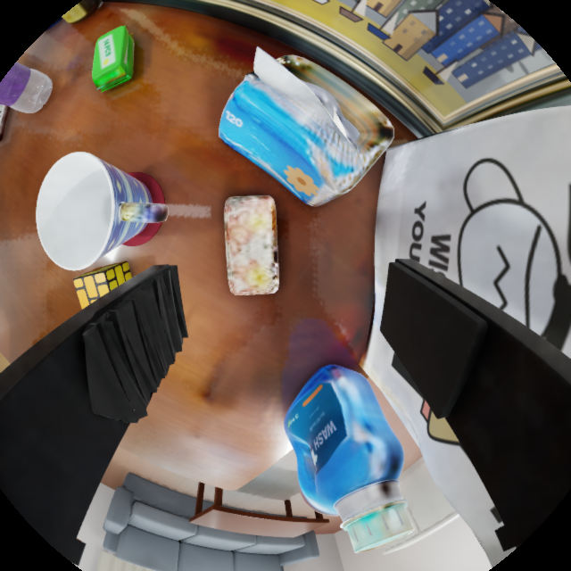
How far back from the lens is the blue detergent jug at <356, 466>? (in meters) roughly 0.172 meters
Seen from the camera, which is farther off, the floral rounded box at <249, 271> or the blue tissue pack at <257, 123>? the floral rounded box
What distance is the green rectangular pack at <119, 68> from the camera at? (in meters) roughly 0.148 meters
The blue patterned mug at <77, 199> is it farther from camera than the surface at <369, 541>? yep
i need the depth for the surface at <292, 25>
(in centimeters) roughly 15.7 centimeters
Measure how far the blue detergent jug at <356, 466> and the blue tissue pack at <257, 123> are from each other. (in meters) roughly 0.309 meters
